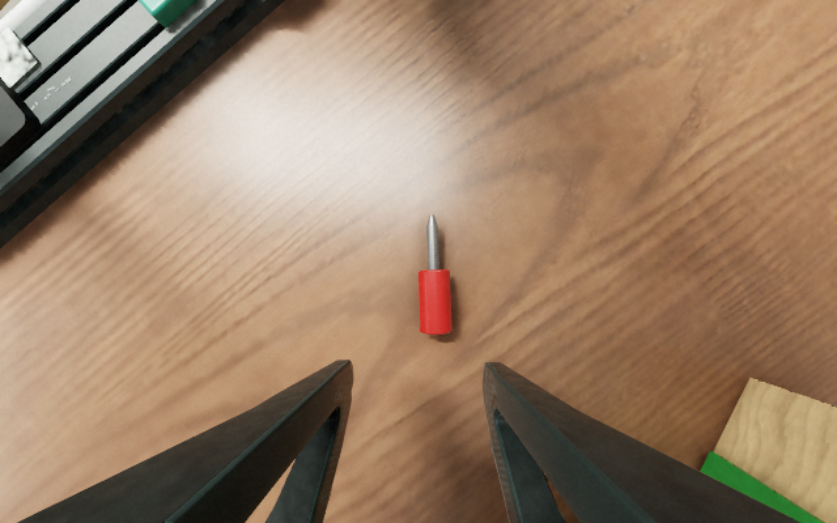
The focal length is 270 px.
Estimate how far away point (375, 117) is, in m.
0.14
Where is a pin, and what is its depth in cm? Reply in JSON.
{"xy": [434, 281], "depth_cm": 12.6}
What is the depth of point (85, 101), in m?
0.13
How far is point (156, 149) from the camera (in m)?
0.15
